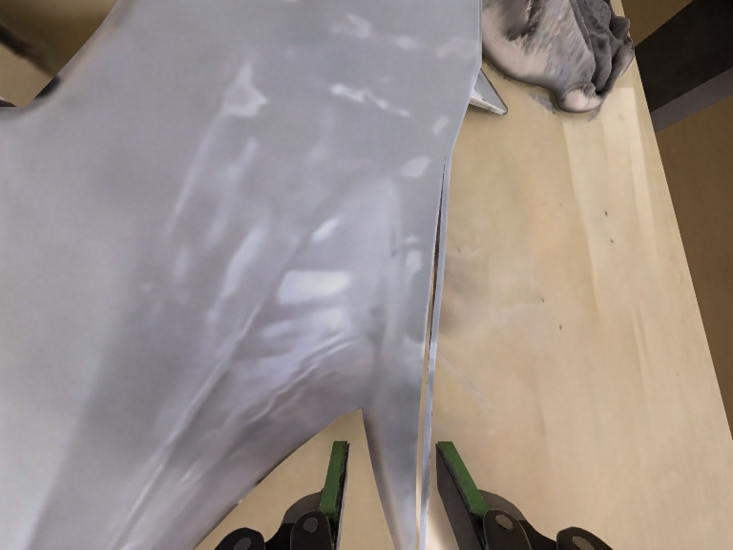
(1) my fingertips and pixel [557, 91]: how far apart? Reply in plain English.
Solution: Measured from the fingertips, pixel [557, 91] is 30.7 centimetres away.
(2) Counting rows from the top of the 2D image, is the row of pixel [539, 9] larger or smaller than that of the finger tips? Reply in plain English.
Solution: The row number is smaller for pixel [539, 9].
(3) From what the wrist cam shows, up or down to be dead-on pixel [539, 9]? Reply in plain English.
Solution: In the camera picture, the jaws need to travel toward pixel [539, 9] by going up.
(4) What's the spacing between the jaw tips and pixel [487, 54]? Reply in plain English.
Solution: The distance separating pixel [487, 54] from the fingertips is 30.0 centimetres.
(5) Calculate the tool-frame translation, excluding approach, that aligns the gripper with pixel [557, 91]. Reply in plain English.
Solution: Aligning the claw with pixel [557, 91] in gripper coordinates takes 15.3 centimetres to the right and 26.2 centimetres up.
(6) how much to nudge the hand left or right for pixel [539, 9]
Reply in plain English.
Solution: Seen from the wrist camera, pixel [539, 9] is offset from the fingertips by 11.2 centimetres to the right.
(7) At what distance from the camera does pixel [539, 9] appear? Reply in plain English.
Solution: The camera sees pixel [539, 9] at a depth of 15.9 centimetres.
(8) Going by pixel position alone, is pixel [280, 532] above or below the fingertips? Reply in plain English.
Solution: Pixel [280, 532] appears below the fingertips in the image.
